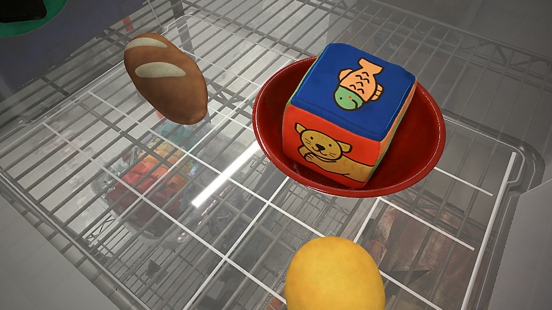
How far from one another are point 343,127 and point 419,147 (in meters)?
0.09

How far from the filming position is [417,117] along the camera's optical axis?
295mm

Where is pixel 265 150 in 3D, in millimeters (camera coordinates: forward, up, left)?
(253, 4, 8)

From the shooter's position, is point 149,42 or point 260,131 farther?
point 149,42

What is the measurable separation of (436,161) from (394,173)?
1.71 inches

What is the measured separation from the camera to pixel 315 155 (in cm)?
27.2

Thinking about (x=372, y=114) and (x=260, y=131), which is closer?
(x=372, y=114)

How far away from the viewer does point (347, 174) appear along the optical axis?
0.27 m

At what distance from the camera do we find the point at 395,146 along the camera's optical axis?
307mm

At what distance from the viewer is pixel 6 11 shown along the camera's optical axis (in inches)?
5.62

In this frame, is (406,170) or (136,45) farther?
(136,45)

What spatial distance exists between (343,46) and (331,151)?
0.277 feet

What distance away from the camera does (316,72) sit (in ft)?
0.81

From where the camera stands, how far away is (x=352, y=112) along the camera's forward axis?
9.07 inches

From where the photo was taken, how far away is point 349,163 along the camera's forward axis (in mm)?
254

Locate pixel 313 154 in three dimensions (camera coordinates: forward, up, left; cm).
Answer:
(27.3, 0.0, -3.2)

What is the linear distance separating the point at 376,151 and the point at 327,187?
0.141 feet
